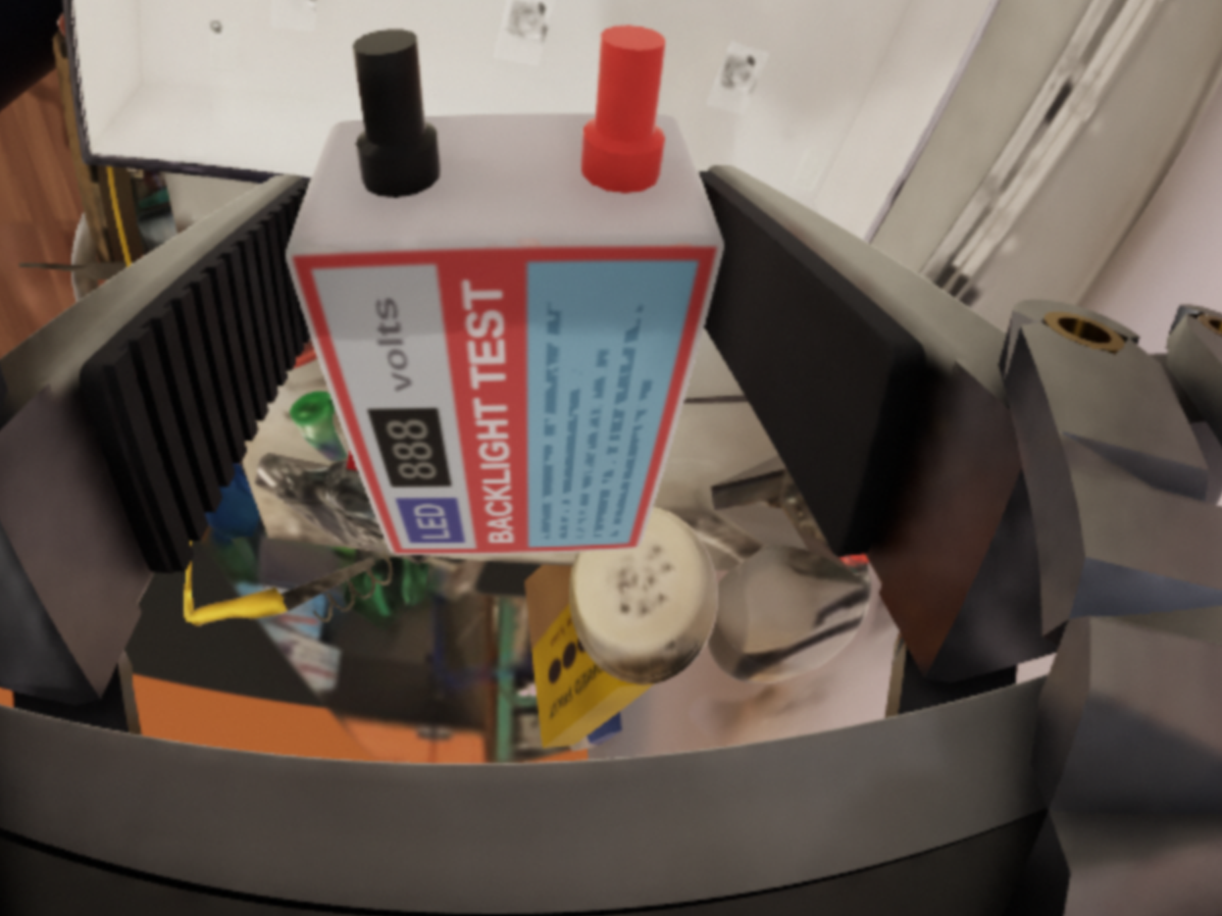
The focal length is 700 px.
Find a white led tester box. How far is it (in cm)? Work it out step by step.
Pixel: (476, 304)
Edges: (297, 294), (713, 287)
Size in the image = √((713 - 297)² + (294 - 287)²) = 416 px
Actual size ≈ 5.5 cm
Distance = focal length · actual size / size in the image = 700 · 5.5 / 416 = 9.3 cm
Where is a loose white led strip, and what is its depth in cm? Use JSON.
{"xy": [994, 178], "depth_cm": 42.2}
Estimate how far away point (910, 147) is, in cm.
38.8
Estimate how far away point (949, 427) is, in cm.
4.3
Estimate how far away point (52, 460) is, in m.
0.04
